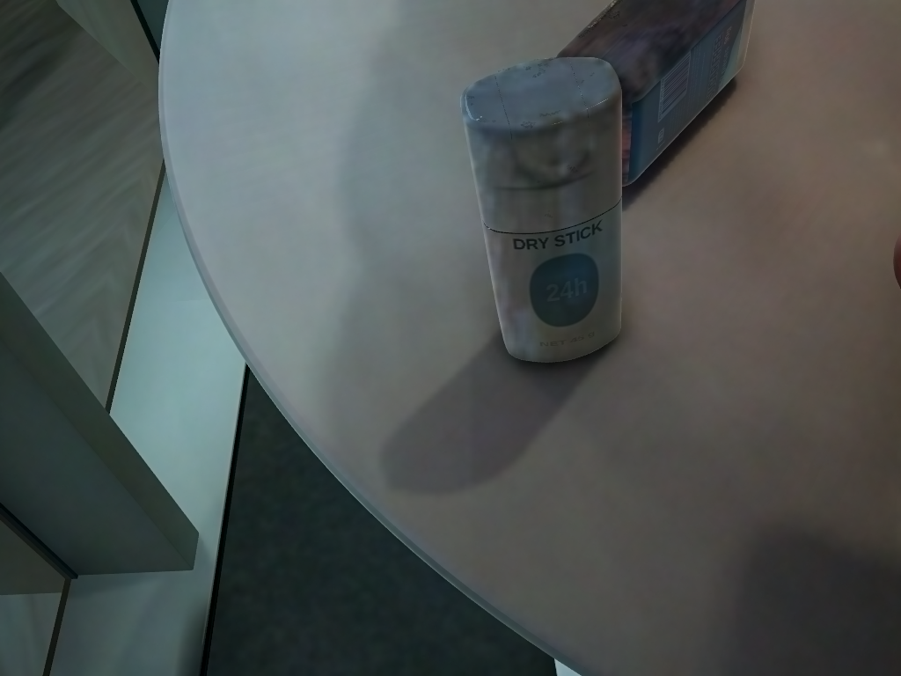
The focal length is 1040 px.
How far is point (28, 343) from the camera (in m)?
1.076
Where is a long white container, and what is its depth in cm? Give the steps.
Position in the image: (582, 290)
Edges: (493, 291), (622, 274)
Apparent size = √((622 − 493)² + (291 − 274)²) = 130 px
Actual size ≈ 4.5 cm
Distance = focal length × actual size / apparent size = 1040 × 4.5 / 130 = 36.0 cm
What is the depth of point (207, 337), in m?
1.742
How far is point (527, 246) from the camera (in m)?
0.330
